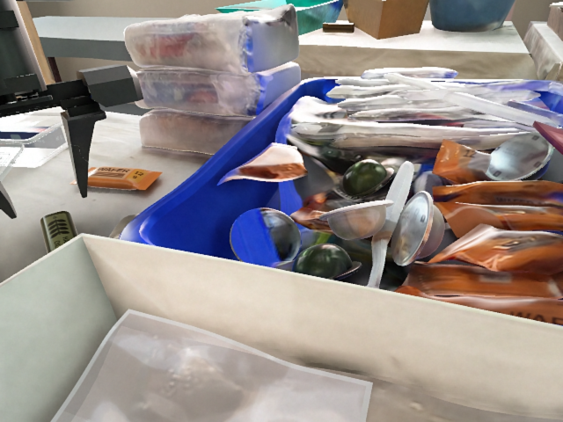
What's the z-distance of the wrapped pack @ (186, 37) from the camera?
Roughly 18.0 inches

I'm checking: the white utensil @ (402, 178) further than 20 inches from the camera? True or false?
False

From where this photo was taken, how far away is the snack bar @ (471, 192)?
Roughly 12.7 inches

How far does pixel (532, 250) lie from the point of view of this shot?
Roughly 10.1 inches

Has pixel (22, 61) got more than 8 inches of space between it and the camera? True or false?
True

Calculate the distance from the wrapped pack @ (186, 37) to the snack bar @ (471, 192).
Roughly 13.4 inches

